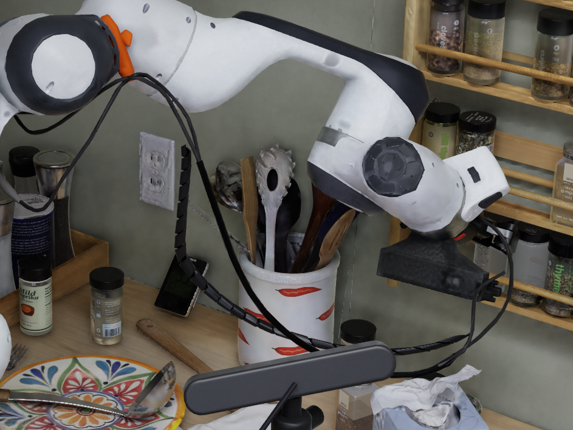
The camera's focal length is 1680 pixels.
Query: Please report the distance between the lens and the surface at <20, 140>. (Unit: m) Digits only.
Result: 2.7
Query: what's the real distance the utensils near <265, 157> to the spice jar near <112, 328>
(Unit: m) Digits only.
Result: 0.3
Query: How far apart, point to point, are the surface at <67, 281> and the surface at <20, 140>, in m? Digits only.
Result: 0.3
